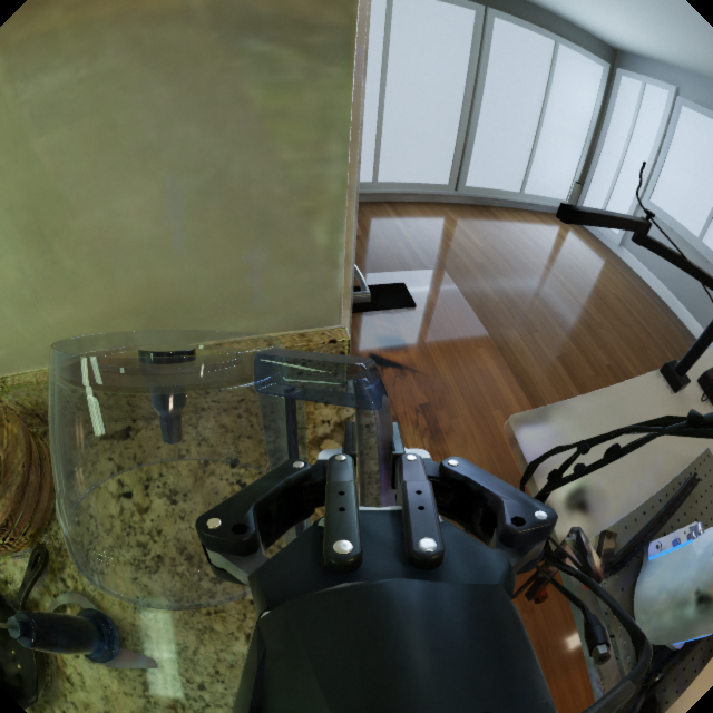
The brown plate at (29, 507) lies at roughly 23 cm from the camera.
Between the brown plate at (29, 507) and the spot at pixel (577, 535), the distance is 63 cm.
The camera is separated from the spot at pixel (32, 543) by 23 cm.
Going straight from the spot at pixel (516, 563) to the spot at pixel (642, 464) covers 54 cm.
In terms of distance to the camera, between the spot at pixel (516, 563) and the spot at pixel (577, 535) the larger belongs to the spot at pixel (577, 535).
